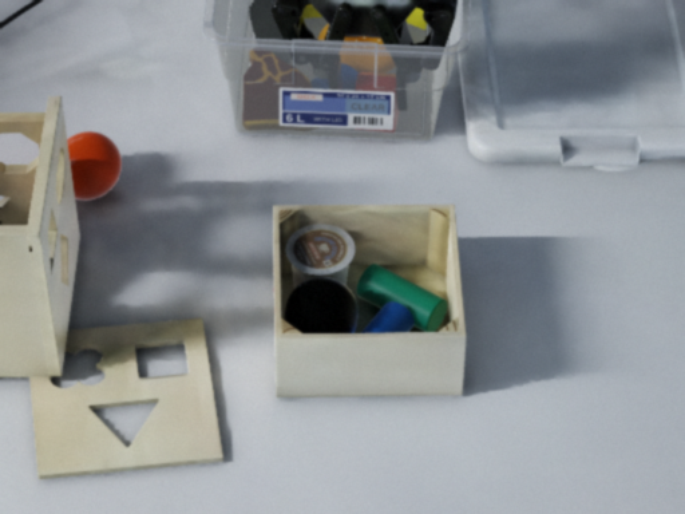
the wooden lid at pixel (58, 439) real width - 0.13 metres.
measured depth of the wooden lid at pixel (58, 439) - 1.80 metres.
